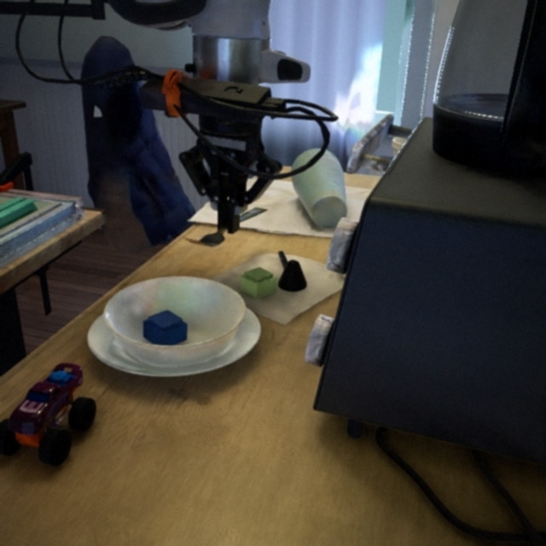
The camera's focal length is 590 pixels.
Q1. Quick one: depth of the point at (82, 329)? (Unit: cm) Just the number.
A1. 63.5

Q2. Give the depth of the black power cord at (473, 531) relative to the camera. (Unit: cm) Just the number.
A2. 39.9

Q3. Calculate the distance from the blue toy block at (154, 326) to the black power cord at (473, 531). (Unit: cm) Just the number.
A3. 34.0

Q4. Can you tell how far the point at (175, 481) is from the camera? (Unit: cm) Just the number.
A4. 44.1

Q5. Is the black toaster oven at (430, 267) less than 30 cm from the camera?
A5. no

